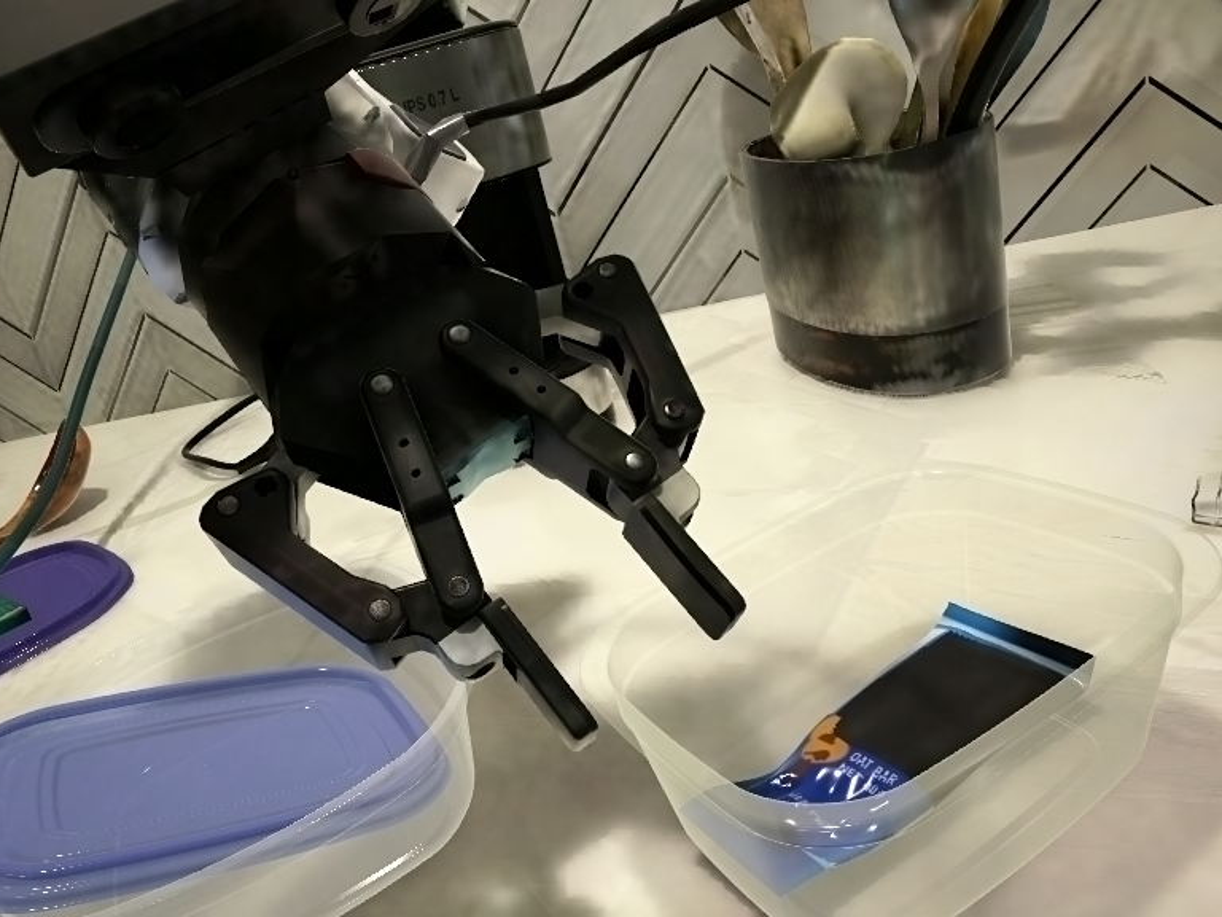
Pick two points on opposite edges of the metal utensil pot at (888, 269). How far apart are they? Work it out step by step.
True size ≈ 13.4 cm
Edges: (870, 154), (914, 394)
Size in the image = √((914 − 870)² + (394 − 154)²) = 244 px
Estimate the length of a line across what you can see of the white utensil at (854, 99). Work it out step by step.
True size ≈ 7.1 cm
Edges: (773, 99), (905, 99)
Size in the image = 905 − 773 = 132 px
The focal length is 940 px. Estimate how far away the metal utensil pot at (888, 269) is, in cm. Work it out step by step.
Distance from the camera = focal length × true size / size in the image = 940 × 13.4 / 244 = 51.6 cm
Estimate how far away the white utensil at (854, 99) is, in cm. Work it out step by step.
Distance from the camera = focal length × true size / size in the image = 940 × 7.1 / 132 = 50.6 cm
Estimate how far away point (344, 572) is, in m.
0.223
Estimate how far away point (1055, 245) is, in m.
0.705
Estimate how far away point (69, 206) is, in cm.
92.5
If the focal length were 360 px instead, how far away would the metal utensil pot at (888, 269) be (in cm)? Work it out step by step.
Distance from the camera = focal length × true size / size in the image = 360 × 13.4 / 244 = 19.8 cm
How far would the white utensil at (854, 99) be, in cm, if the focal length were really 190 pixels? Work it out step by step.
Distance from the camera = focal length × true size / size in the image = 190 × 7.1 / 132 = 10.2 cm
